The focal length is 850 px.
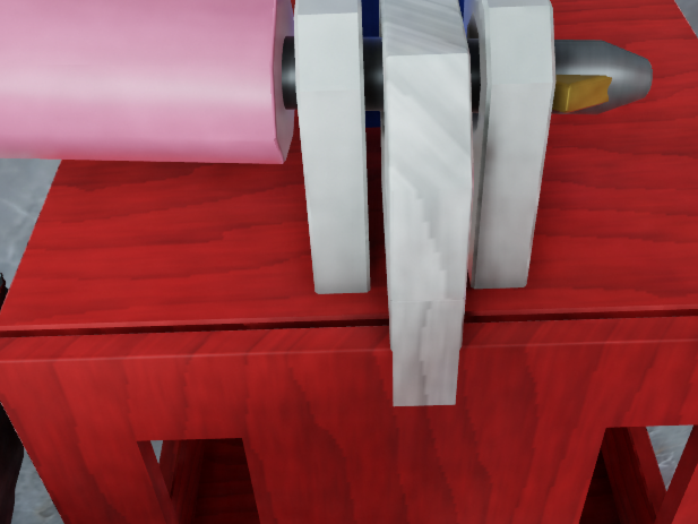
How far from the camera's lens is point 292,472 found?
0.084 metres

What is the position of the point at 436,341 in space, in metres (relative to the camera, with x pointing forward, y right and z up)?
(0.071, 0.007, -0.007)

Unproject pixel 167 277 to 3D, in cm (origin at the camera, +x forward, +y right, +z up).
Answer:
(7.9, -1.7, -0.1)

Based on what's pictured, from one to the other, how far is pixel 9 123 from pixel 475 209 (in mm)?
38

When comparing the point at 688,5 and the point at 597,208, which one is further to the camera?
the point at 688,5

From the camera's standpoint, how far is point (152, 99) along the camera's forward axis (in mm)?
66

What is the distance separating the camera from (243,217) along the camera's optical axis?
8.5 centimetres

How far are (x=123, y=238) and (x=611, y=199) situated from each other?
48mm

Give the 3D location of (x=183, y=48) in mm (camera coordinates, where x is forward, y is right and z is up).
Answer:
(65, -13, 16)

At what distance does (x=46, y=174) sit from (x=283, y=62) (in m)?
0.174

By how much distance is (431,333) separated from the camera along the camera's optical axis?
0.070m

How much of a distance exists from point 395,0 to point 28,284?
4.2cm

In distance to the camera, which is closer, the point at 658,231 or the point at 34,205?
the point at 658,231

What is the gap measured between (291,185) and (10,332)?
0.031 m

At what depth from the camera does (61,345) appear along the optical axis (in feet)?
0.240

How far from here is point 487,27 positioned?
0.062m

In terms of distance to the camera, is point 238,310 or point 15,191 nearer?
point 238,310

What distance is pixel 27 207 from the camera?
231mm

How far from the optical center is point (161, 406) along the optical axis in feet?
0.252

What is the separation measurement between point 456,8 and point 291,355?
3.1cm

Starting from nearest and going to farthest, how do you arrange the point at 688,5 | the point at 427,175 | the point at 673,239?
the point at 427,175
the point at 673,239
the point at 688,5

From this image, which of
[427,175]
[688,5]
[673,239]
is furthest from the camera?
[688,5]

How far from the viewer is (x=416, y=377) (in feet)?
0.243
